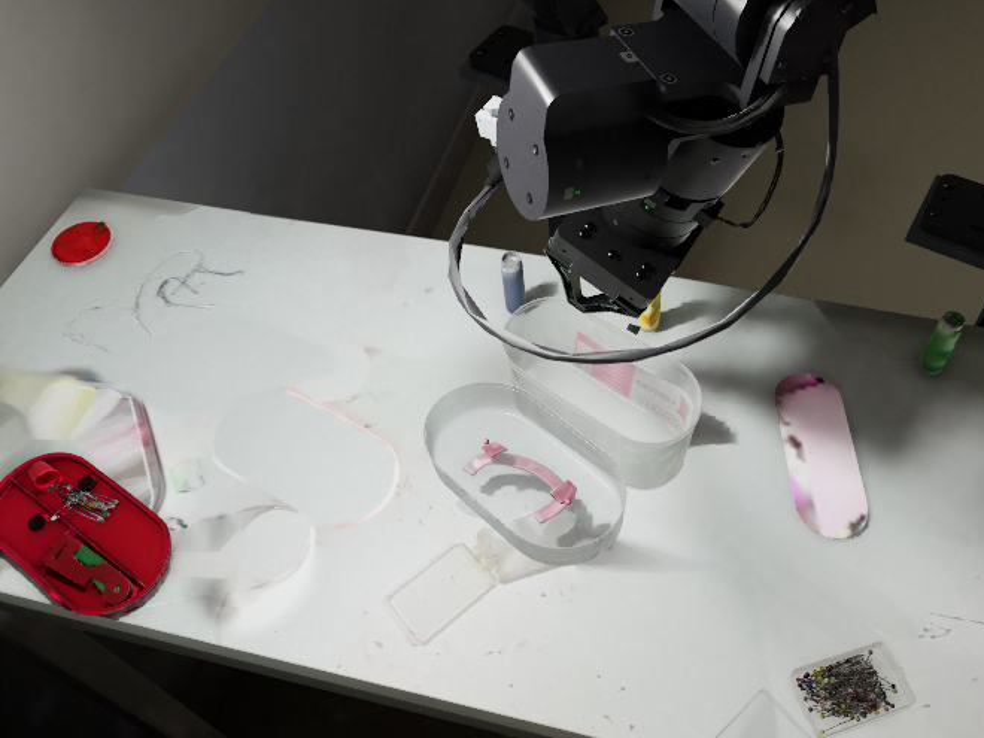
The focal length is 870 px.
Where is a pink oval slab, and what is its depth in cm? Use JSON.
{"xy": [813, 439], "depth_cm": 61.0}
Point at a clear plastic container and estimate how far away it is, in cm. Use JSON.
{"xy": [531, 448], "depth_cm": 58.1}
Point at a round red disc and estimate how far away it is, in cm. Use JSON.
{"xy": [70, 246], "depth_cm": 74.0}
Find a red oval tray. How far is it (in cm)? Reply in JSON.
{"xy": [123, 535], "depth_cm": 57.5}
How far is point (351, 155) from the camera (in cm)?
141.8
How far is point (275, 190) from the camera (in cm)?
120.0
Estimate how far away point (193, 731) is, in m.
1.051
